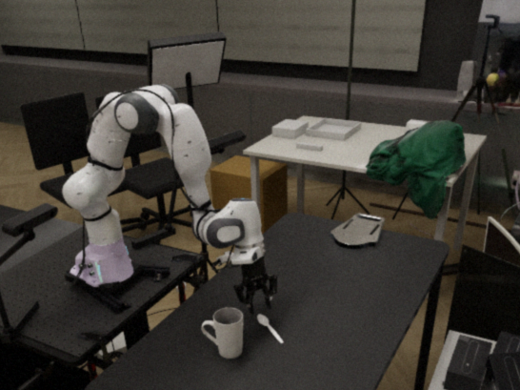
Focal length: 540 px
Measured across, the white mug comes to 12 cm.
Of the metal mounting plate and the white tray near (x=324, y=131), nearest the camera position is the metal mounting plate.
